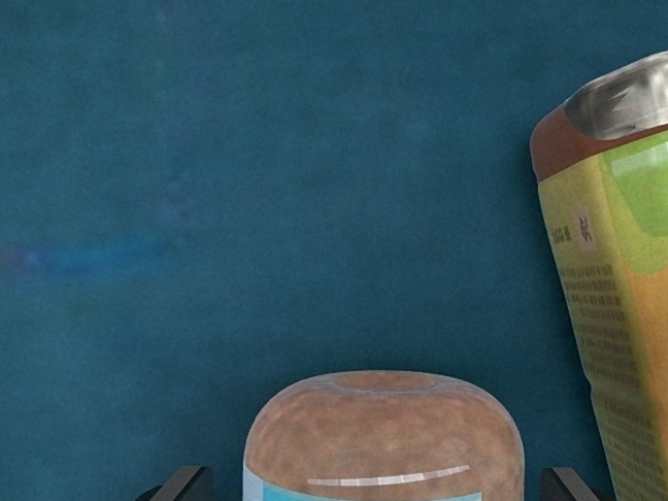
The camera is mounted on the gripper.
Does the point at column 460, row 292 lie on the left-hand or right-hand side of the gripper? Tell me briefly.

My answer: right.

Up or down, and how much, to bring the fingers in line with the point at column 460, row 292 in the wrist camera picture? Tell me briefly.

Moving 0.052 meters up aligns it.

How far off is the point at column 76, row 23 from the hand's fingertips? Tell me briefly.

I estimate 0.163 meters.

